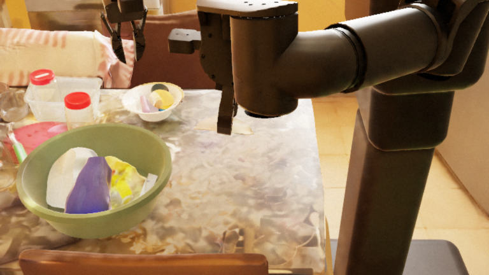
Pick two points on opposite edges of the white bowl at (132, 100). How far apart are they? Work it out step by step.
Real size ≈ 15.0 cm
Opposite edges: (121, 101), (181, 101)
Size in the image = 181 - 121 = 60 px
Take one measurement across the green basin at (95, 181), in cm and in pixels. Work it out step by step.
Real size ≈ 27.9 cm
Opposite edges: (21, 200), (171, 162)
Size in the image = √((171 - 21)² + (200 - 162)²) = 155 px
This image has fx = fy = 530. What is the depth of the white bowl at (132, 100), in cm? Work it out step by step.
Distance = focal length · real size / size in the image = 530 · 15.0 / 60 = 132.5 cm
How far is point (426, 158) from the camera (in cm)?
106.4
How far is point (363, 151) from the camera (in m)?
1.10
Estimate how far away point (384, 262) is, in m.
1.24
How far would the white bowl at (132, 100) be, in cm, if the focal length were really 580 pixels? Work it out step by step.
Distance = focal length · real size / size in the image = 580 · 15.0 / 60 = 145.0 cm
